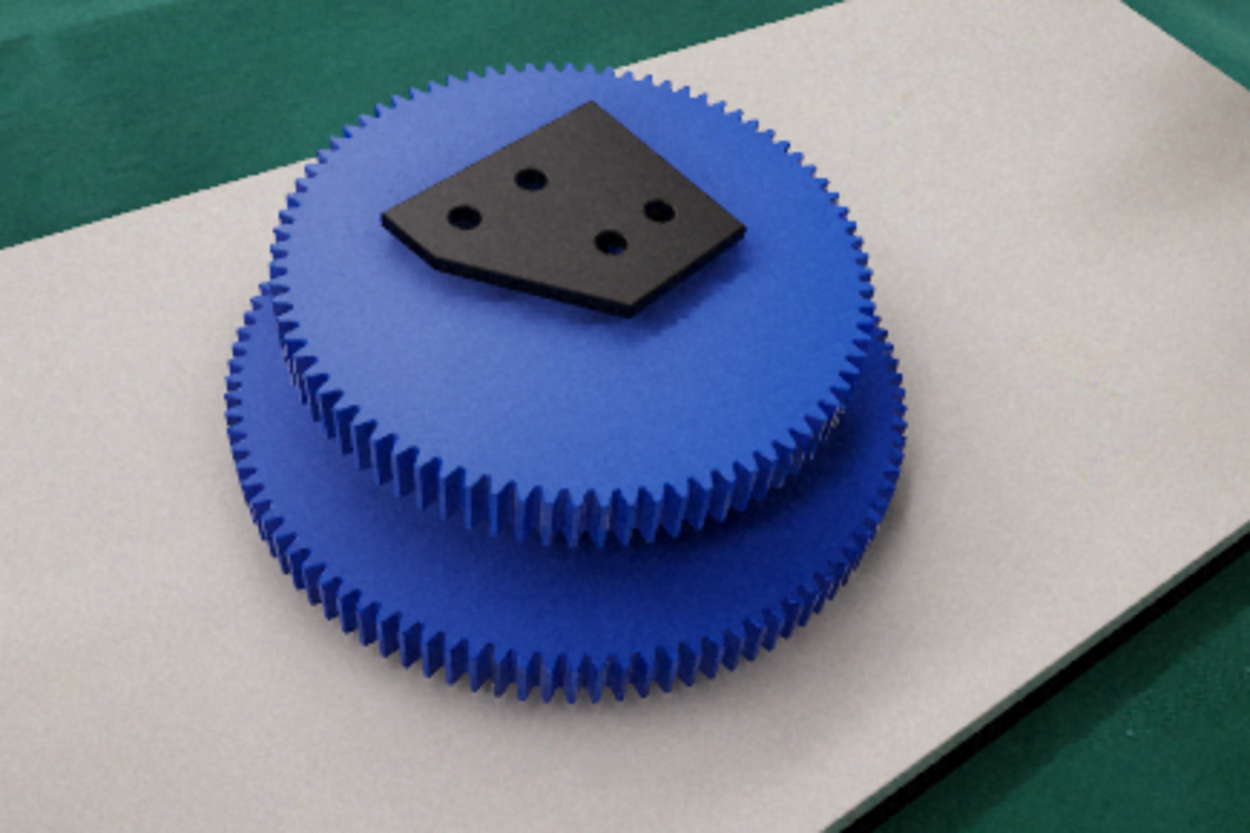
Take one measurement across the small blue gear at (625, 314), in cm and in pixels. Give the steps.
Real size ≈ 11.6 cm
Edges: (270, 255), (867, 354)
Size in the image = √((867 - 270)² + (354 - 255)²) = 605 px
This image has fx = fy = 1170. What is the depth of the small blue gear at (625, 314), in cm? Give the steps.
Depth = focal length × real size / size in the image = 1170 × 11.6 / 605 = 22.4 cm
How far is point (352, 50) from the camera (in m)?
0.38
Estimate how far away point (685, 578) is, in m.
0.23
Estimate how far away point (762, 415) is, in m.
0.22
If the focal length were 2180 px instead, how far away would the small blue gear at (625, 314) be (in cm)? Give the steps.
Depth = focal length × real size / size in the image = 2180 × 11.6 / 605 = 41.8 cm
